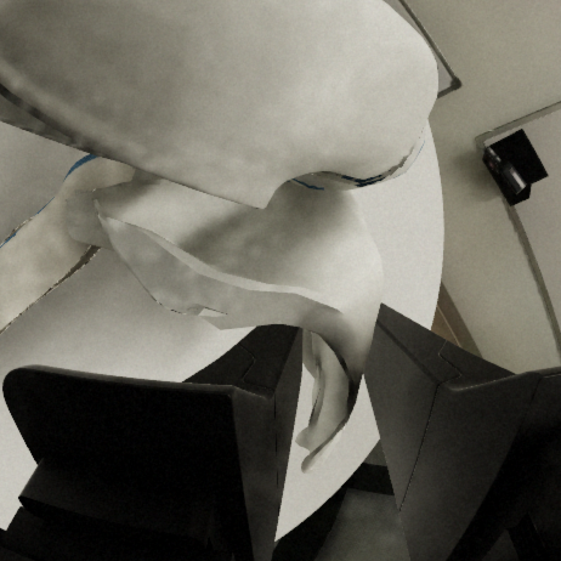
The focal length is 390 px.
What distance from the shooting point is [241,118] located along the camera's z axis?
2.8 cm

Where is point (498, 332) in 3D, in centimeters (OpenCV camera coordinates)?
(105.2, 27.3, 169.1)

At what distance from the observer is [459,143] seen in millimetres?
1232

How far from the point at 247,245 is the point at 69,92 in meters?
0.055

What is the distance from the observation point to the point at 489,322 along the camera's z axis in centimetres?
168.5

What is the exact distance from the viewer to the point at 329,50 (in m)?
0.031

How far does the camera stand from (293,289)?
2.12 inches

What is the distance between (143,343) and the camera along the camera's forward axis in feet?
0.763

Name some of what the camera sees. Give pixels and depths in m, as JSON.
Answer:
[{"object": "white towel", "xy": [272, 96], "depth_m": 0.029}]

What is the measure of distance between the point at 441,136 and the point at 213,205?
1.392m

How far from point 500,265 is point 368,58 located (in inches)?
66.42

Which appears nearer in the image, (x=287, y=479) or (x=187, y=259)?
(x=187, y=259)

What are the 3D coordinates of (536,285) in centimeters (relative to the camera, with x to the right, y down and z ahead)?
(107.6, 4.9, 141.2)

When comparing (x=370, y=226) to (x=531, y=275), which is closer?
(x=370, y=226)

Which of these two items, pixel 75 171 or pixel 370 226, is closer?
pixel 75 171

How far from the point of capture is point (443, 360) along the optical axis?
65mm

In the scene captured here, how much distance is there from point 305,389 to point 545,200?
1315 mm

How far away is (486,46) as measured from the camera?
94.8 centimetres
